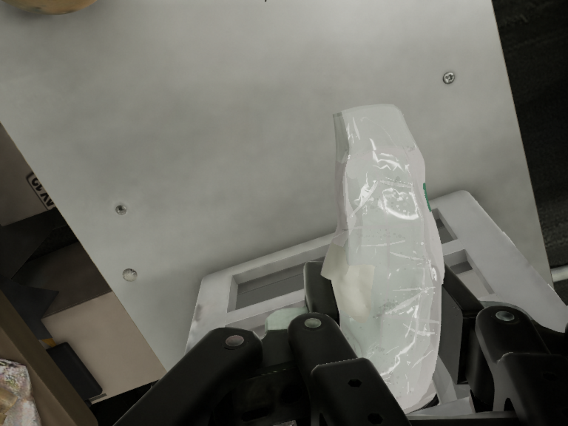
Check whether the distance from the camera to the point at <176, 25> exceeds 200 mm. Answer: yes
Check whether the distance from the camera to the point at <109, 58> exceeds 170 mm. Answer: yes
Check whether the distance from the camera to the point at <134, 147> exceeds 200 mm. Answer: yes
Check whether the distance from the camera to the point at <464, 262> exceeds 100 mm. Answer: yes
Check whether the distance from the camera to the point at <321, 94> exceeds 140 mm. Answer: yes
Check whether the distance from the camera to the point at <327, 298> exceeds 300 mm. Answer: no
